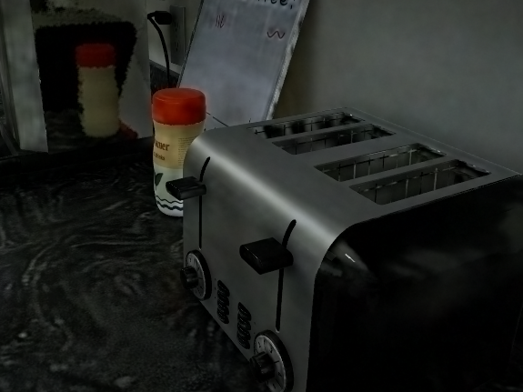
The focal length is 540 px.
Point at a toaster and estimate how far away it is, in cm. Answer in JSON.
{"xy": [397, 278], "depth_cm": 37.1}
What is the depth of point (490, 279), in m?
0.426
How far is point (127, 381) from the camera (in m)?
0.483
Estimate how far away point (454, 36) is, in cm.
55.9
